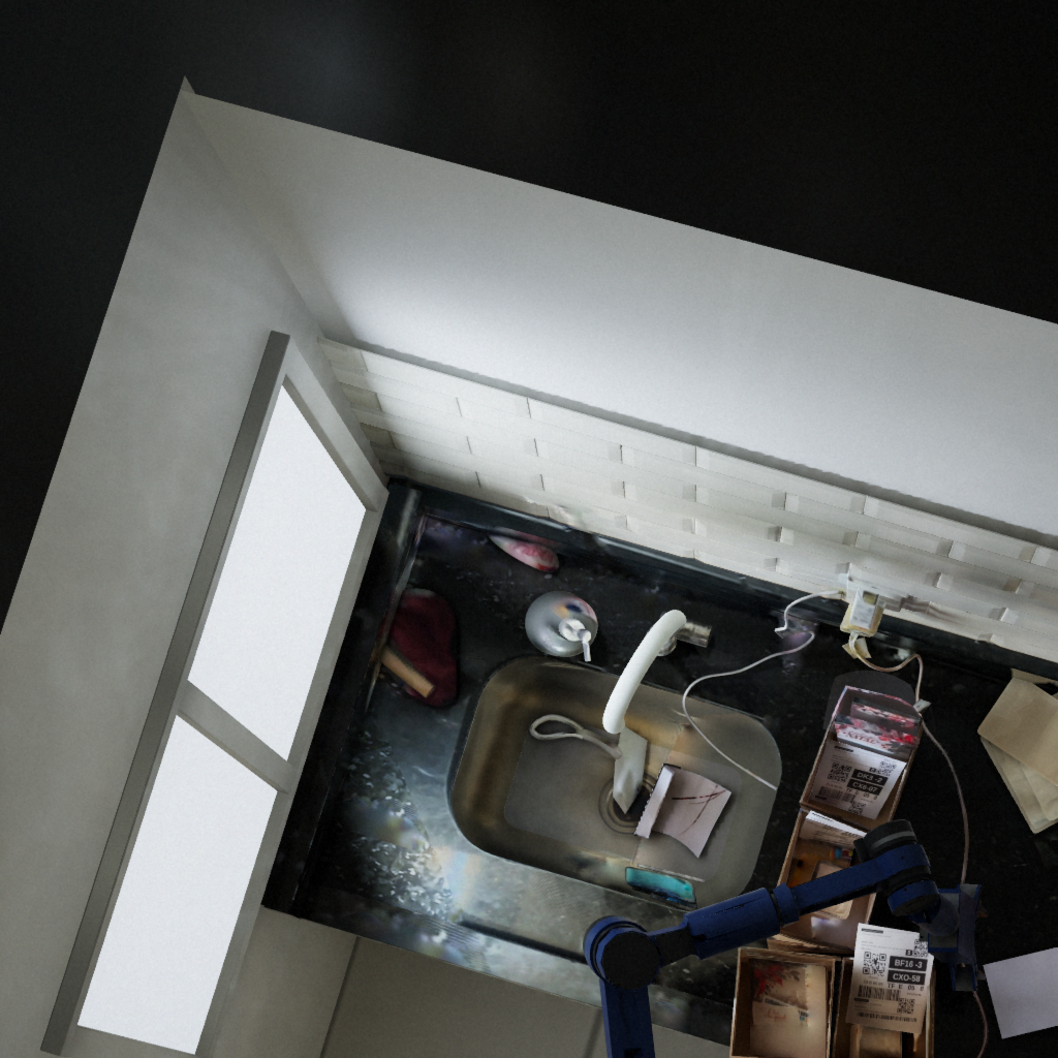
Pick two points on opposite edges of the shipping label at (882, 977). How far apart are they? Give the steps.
Actual size ~ 10.2 cm
Endpoints: (852, 972), (928, 985)
Apparent size = sqrt((928 - 852)**2 + (985 - 972)**2) = 77 px
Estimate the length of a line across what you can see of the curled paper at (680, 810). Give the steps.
Actual size ~ 10.0 cm
Endpoints: (649, 797), (714, 824)
Apparent size = sqrt((714 - 649)**2 + (824 - 797)**2) = 70 px
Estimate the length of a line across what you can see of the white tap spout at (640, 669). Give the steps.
Actual size ~ 17.9 cm
Endpoints: (606, 729), (676, 610)
Apparent size = sqrt((676 - 606)**2 + (729 - 610)**2) = 138 px
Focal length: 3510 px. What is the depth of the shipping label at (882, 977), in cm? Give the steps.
Depth = focal length * actual size / apparent size = 3510 * 10.2 / 77 = 465.0 cm
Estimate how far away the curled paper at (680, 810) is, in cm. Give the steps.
Depth = focal length * actual size / apparent size = 3510 * 10.0 / 70 = 501.4 cm
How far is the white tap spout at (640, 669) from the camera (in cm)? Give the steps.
Depth = focal length * actual size / apparent size = 3510 * 17.9 / 138 = 455.3 cm
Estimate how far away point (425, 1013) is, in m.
5.698
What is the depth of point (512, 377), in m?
4.140
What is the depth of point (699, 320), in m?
3.587
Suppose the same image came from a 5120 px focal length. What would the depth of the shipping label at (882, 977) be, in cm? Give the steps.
Depth = focal length * actual size / apparent size = 5120 * 10.2 / 77 = 678.2 cm
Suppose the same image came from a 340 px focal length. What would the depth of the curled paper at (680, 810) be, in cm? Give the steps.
Depth = focal length * actual size / apparent size = 340 * 10.0 / 70 = 48.6 cm
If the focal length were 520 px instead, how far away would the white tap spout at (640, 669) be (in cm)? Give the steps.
Depth = focal length * actual size / apparent size = 520 * 17.9 / 138 = 67.4 cm
